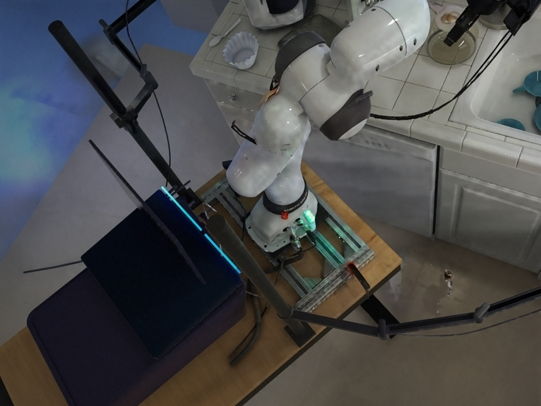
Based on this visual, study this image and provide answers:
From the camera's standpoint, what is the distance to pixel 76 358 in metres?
1.462

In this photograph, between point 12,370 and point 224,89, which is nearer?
point 12,370

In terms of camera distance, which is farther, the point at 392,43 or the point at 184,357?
the point at 184,357

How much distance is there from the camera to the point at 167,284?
4.734 feet

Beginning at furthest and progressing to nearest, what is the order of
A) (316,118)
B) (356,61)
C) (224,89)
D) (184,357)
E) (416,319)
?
(416,319) > (224,89) > (184,357) > (316,118) > (356,61)

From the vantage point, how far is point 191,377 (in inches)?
61.79

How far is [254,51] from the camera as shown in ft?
6.340

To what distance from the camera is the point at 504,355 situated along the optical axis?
2.195 m

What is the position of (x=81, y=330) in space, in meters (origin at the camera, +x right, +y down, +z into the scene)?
(-0.503, 0.337, 1.494)

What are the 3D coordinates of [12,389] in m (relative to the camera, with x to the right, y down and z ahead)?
(-0.767, 0.556, 1.675)

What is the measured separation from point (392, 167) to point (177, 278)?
2.911 ft

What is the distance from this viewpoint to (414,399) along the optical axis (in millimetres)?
2203

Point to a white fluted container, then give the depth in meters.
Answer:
(239, 51), 1.965 meters

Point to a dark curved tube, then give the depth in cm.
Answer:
(245, 351), 155.2 cm

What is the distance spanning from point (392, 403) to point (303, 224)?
101.5 cm

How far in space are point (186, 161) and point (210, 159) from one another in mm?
132

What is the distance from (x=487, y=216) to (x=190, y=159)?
1.559 m

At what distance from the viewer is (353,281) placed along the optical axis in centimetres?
158.4

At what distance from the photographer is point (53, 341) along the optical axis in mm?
1497
